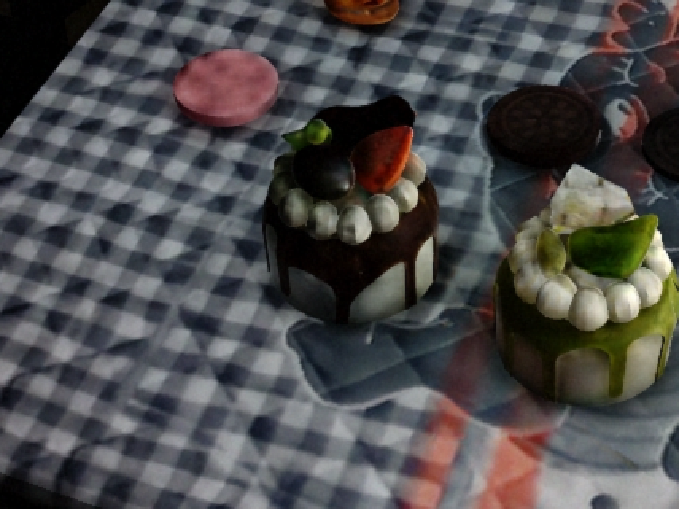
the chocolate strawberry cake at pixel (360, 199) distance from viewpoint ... 0.669 m
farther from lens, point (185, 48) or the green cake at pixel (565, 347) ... Point (185, 48)
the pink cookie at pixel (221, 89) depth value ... 0.783 m
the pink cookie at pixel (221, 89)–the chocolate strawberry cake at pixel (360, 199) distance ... 0.138 m
